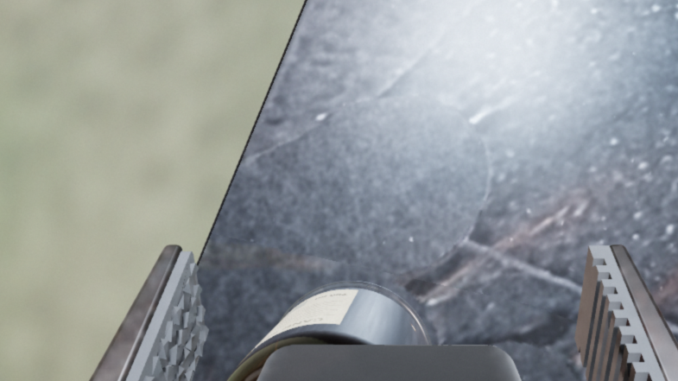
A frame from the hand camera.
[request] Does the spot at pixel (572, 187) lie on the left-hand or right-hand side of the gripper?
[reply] right
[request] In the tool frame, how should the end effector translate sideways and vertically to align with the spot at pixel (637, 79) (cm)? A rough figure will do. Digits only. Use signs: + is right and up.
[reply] 14, -8
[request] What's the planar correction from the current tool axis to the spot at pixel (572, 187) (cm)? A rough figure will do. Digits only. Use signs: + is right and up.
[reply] 10, -13
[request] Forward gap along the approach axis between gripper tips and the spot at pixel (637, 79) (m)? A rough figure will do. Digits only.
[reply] 0.28
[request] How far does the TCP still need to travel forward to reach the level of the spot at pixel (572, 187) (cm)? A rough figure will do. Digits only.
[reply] 25
